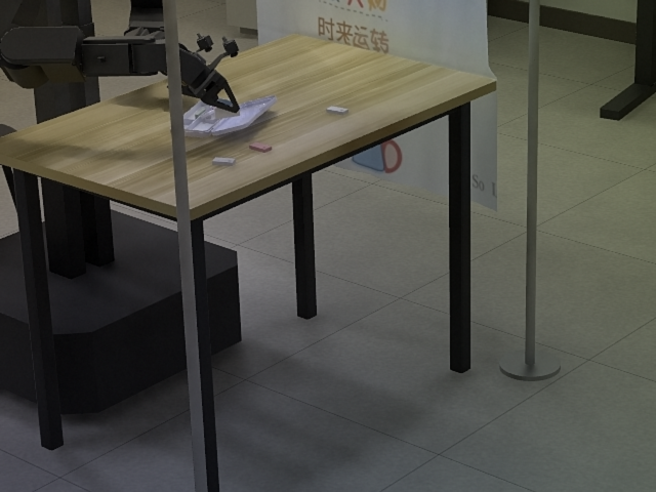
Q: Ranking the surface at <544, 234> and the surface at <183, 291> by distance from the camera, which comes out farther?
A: The surface at <544, 234>.
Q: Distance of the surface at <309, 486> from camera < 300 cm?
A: No.
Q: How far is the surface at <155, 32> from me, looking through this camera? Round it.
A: 420 cm.
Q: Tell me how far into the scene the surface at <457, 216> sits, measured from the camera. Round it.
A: 443 cm.
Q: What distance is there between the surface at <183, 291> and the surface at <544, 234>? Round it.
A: 201 cm.
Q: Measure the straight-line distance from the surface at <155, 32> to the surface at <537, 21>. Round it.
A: 86 cm.
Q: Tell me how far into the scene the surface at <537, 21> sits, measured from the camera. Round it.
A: 425 cm.
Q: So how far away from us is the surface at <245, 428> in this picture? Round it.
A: 436 cm.
